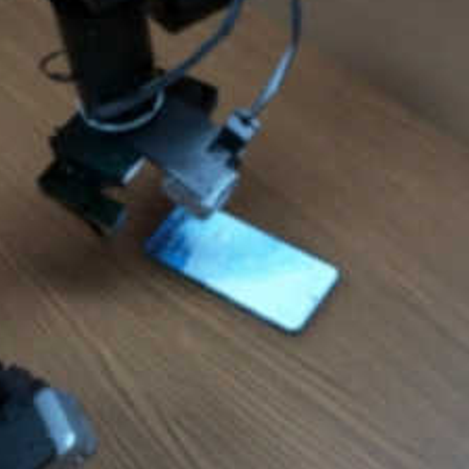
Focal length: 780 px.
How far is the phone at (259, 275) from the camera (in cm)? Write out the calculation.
Real span ≈ 15.8 cm
Edges: (159, 225), (320, 305)
Span in pixels = √((320 − 159)² + (305 − 225)²) = 180 px
Distance from the camera = focal length × real span / span in pixels = 780 × 15.8 / 180 = 68.5 cm
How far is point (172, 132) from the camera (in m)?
0.532
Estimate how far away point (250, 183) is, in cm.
71.0
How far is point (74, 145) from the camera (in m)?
0.546
